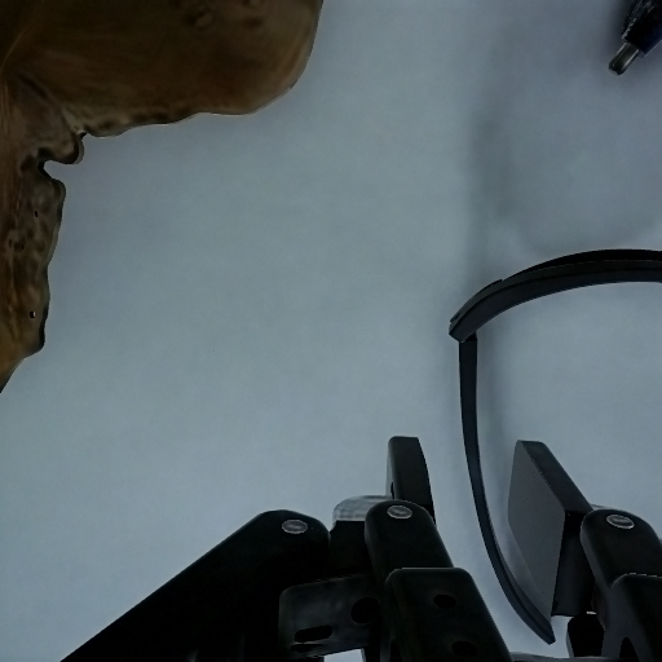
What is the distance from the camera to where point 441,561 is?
10.5 centimetres

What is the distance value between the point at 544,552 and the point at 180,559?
0.158m

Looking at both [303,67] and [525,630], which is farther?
[525,630]

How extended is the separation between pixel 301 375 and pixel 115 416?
0.230 ft

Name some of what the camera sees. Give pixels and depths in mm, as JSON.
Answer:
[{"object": "black sunglasses", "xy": [481, 307], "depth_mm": 186}]

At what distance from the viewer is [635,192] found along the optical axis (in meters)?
0.206

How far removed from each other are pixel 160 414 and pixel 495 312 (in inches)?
4.90

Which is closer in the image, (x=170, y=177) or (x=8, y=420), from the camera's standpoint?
(x=170, y=177)

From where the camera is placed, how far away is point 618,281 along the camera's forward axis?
172 millimetres

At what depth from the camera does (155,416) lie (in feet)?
0.798

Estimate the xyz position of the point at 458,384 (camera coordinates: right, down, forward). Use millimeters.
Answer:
(42, 18, 226)

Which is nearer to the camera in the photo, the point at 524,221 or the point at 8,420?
the point at 524,221

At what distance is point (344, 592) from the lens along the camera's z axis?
4.42 inches

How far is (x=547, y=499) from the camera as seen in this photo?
0.449ft

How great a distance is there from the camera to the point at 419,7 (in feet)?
0.666

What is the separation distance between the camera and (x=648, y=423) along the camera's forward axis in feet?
0.723

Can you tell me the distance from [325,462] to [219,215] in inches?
3.60

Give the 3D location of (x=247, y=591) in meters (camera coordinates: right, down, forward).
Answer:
(-0.012, 0.037, 0.097)
